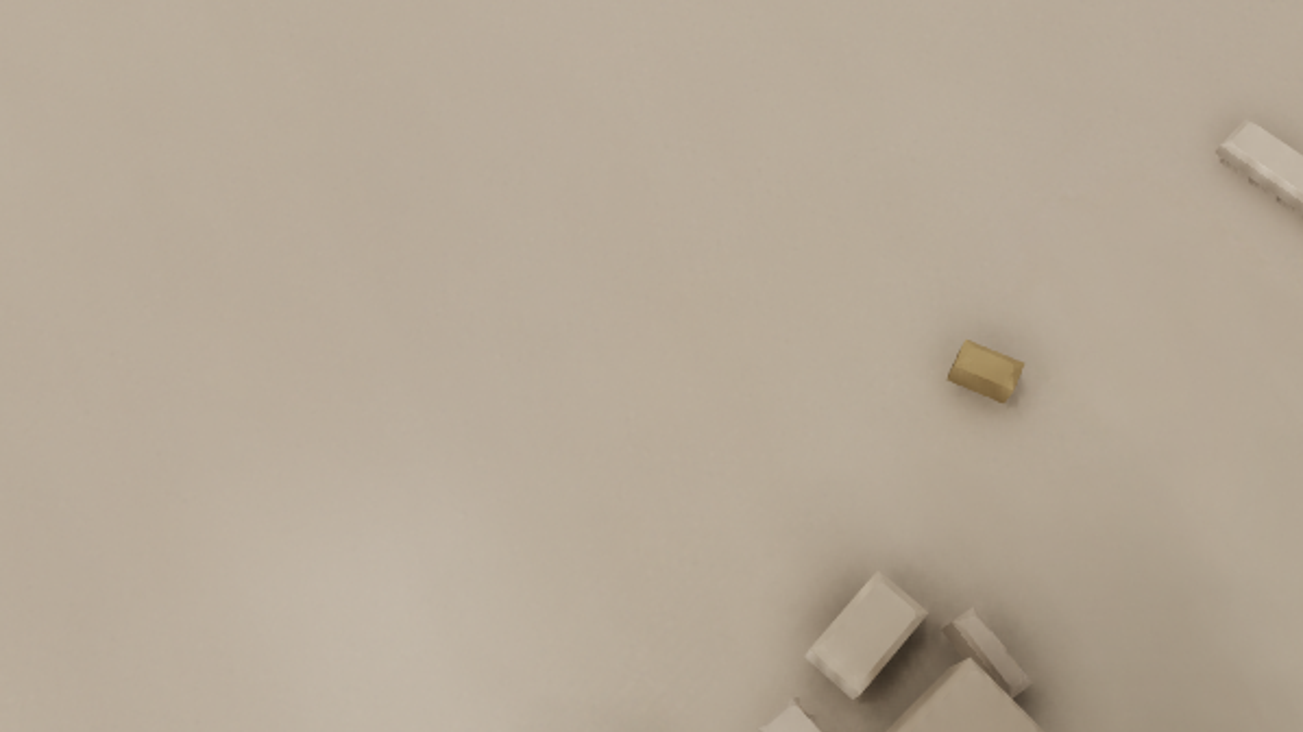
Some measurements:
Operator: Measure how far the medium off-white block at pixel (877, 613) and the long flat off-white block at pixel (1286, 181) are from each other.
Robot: 117 millimeters.
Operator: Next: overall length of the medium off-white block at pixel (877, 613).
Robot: 18 millimeters.
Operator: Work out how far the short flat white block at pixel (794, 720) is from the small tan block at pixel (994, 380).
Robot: 68 millimeters.
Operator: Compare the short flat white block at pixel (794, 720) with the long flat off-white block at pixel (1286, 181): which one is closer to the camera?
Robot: The short flat white block.
